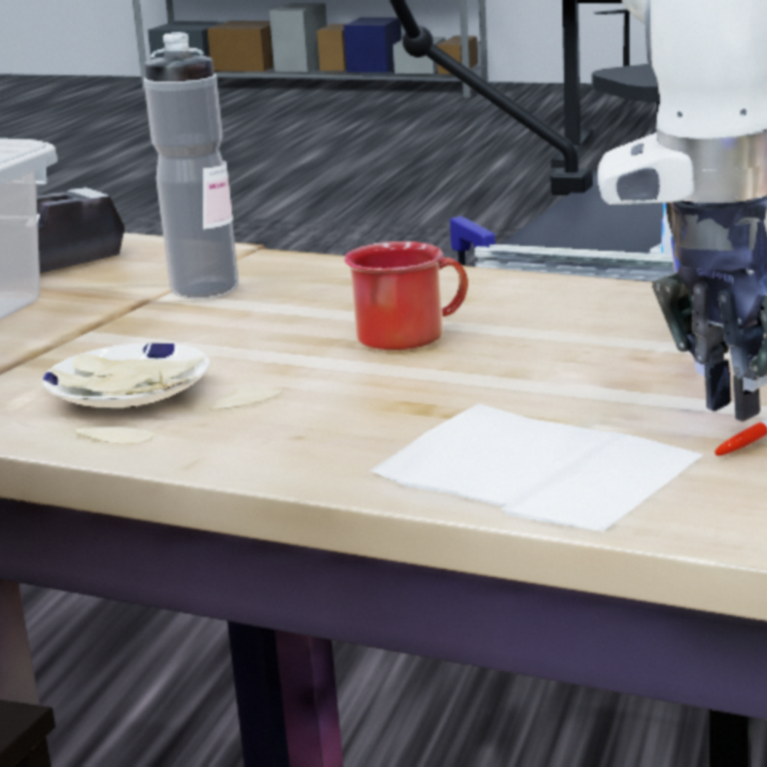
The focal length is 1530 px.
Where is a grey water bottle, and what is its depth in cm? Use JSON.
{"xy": [184, 181], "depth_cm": 152.3}
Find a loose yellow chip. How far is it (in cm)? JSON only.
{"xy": [227, 401], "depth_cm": 129.2}
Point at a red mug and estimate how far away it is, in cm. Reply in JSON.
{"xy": [397, 318], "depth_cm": 139.1}
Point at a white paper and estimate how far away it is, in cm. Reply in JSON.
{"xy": [579, 476], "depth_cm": 112.4}
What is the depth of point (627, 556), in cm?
101.9
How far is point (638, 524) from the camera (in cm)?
105.3
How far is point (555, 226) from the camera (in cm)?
198.3
